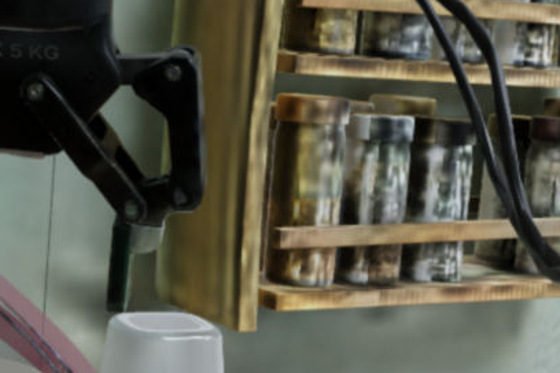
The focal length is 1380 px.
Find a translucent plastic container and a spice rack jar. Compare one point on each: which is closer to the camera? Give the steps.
Translucent plastic container: pixel (179, 353), depth ≈ 62.6 cm
Spice rack jar: pixel (305, 154), depth ≈ 75.1 cm
Depths: 62.6 < 75.1
Closer: translucent plastic container
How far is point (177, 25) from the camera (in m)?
0.79
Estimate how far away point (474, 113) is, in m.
0.45
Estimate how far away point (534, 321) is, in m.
1.01
